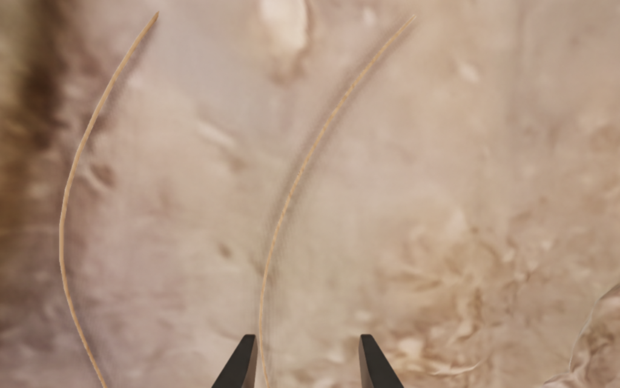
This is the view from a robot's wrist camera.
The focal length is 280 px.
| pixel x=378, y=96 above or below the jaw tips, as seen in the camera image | above |
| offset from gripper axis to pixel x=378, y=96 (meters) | right by 0.040, up by 0.068 |
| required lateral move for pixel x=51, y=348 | left |
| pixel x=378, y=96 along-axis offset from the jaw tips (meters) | 0.104 |
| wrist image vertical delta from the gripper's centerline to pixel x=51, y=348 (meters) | down by 0.101 |
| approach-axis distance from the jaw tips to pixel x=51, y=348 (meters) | 0.059 |
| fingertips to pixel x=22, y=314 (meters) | 0.231 |
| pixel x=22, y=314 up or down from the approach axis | down |
